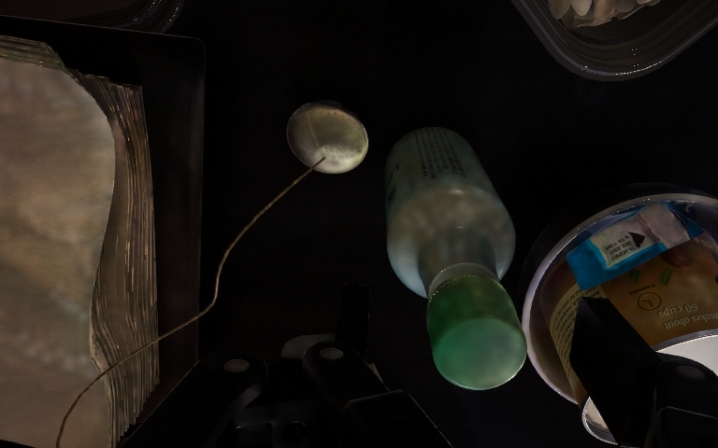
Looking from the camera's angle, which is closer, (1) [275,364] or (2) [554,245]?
(1) [275,364]

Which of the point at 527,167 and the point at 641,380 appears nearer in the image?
the point at 641,380

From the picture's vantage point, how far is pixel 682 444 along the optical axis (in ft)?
0.30

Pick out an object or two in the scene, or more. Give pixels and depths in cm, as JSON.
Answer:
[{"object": "small round disc", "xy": [330, 144], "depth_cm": 27.9}, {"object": "blue packet", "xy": [658, 234], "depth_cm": 22.3}, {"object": "bottle", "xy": [448, 232], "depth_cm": 19.8}]

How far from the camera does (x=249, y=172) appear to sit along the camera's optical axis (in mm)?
312

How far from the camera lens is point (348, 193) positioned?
1.032 ft

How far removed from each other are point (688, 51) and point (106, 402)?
0.32 metres

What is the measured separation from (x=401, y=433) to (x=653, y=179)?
10.54 inches

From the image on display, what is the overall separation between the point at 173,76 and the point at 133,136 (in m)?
0.03

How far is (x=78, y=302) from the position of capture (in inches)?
9.40

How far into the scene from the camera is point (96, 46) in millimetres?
251

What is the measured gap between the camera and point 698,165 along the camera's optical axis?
303mm

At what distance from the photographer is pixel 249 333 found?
1.151 feet

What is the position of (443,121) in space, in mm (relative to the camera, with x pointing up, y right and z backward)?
(52, 43, -298)

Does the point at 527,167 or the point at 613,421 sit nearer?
the point at 613,421

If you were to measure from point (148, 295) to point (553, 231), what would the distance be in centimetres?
19.5

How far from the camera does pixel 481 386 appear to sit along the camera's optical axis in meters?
0.16

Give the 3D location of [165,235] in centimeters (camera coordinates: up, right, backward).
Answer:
(-0.6, -9.4, -28.5)
